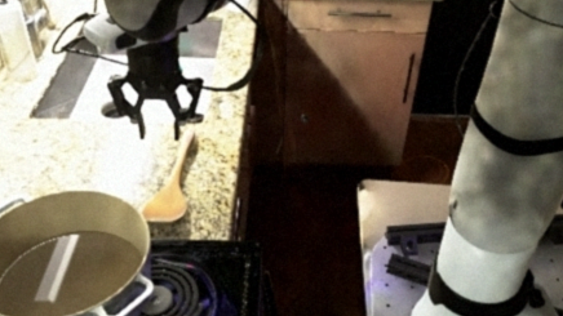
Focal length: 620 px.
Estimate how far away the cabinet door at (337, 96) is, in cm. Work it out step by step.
Actual size ≈ 45.7 cm
Edges: (285, 94), (412, 99)
Size in pixels = √((412 - 285)² + (99 - 94)²) = 127 px
Distance from the camera = focal length · actual size / size in pixels = 620 · 45.7 / 127 = 223.1 cm
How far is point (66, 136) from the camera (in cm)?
133.6
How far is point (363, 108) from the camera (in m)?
2.25
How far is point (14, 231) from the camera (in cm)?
93.9
